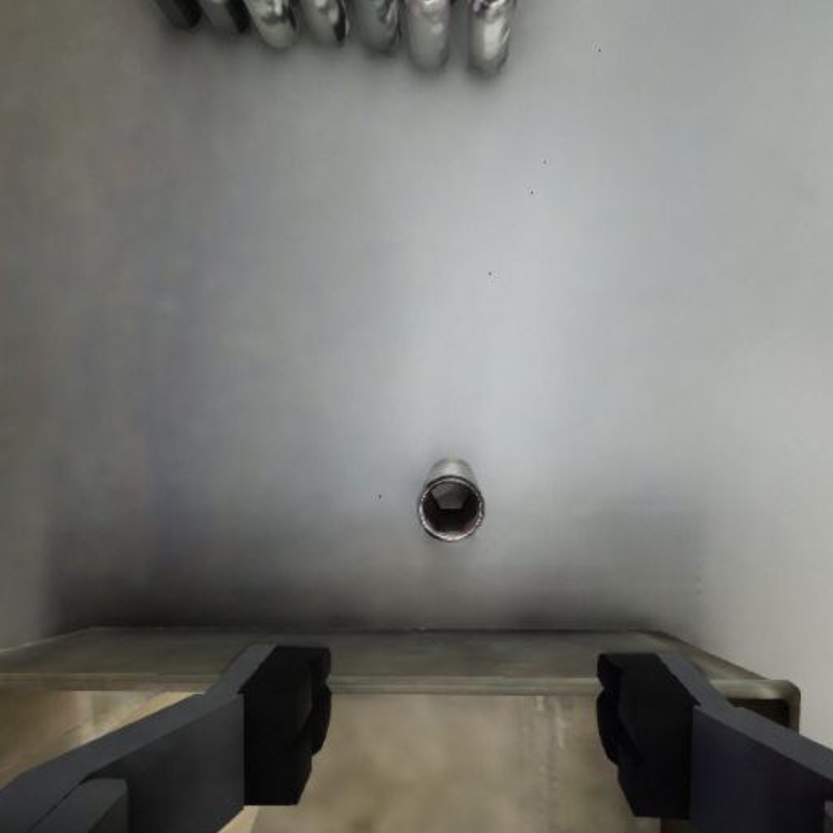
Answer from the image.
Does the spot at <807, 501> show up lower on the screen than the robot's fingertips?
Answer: No
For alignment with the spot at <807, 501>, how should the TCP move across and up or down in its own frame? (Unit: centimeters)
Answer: 12.6 centimeters to the right, 2.3 centimeters up
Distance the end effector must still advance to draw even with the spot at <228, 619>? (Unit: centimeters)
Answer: 7.3 centimeters
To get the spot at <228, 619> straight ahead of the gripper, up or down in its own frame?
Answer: Down
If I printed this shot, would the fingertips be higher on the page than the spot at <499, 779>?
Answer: Yes
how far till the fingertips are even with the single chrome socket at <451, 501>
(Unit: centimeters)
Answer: 4.9 centimeters
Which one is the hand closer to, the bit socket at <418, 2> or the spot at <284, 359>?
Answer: The spot at <284, 359>
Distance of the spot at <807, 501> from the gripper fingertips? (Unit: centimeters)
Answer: 14.7 centimeters
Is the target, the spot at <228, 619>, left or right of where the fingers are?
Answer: Left
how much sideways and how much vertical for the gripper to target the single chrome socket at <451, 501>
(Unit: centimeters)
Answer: 0.3 centimeters to the left, 2.7 centimeters up
